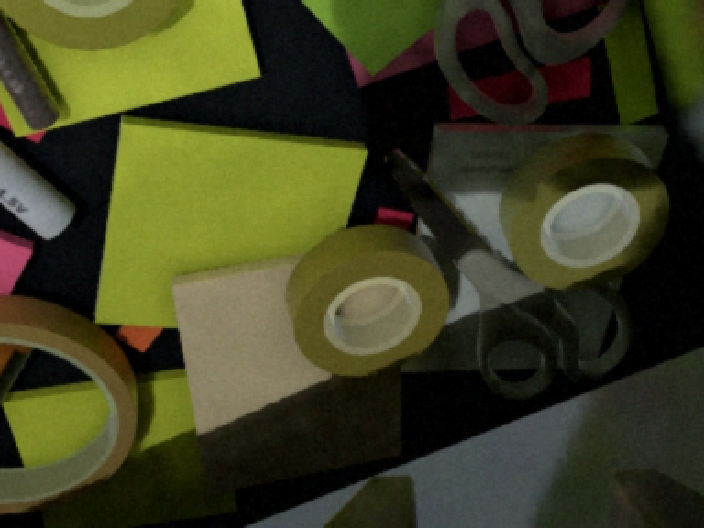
the dark battery at [28, 96] camera distance: 12.1 inches.
measured distance point [112, 376] to the grey scissors at [479, 261]: 5.1 inches.
viewer distance to the small yellow tape roll at [543, 171]: 13.8 inches.
nearest to cam (point [440, 457]|the grey scissors at [479, 261]): Point [440, 457].
